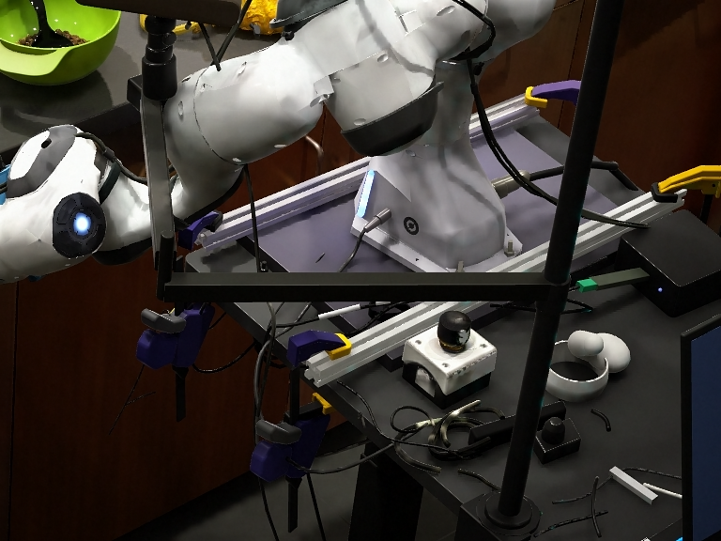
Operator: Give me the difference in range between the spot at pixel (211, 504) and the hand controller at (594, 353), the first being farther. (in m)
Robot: ~0.97 meters.
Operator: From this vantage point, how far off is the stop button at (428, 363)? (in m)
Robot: ~2.79 meters.
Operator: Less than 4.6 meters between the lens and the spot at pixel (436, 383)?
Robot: Yes.
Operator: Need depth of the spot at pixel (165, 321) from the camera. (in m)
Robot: ~2.92 meters.
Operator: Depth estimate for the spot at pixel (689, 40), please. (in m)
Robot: ~3.90 meters.
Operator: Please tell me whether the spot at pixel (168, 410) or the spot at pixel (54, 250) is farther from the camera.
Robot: The spot at pixel (168, 410).
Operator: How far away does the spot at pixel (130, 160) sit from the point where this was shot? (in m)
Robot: ~3.15 meters.
